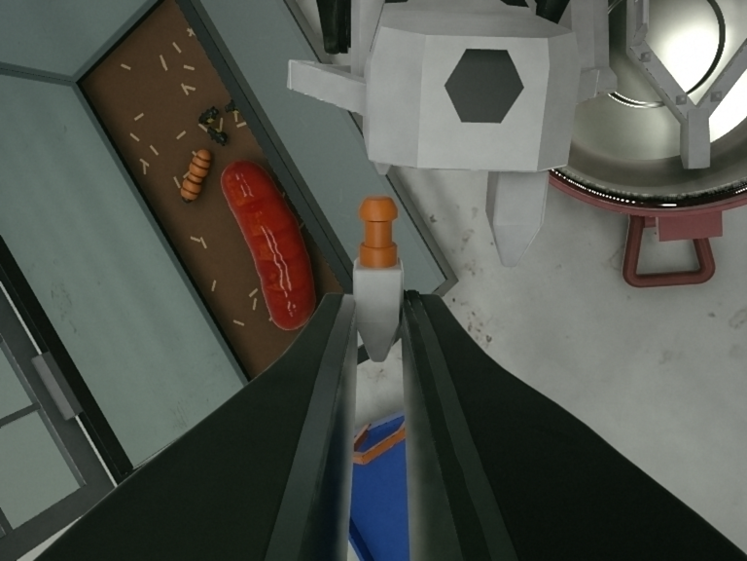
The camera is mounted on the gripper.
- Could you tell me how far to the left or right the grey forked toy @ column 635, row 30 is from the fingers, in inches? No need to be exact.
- 4 inches to the right
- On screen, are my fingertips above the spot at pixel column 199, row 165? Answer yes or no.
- no
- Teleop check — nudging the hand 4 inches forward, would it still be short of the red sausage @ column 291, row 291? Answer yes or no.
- yes
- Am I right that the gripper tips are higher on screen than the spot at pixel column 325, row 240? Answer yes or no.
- no
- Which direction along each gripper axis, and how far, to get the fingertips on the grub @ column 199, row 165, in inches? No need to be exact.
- 4 inches to the left; 0 inches up; 9 inches forward
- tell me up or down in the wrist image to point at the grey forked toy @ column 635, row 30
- up
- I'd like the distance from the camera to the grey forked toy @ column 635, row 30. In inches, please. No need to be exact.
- 9 inches
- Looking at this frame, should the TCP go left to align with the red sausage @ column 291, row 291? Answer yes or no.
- yes
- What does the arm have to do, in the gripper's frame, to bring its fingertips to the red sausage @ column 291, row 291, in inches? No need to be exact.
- 2 inches to the left; 2 inches down; 7 inches forward
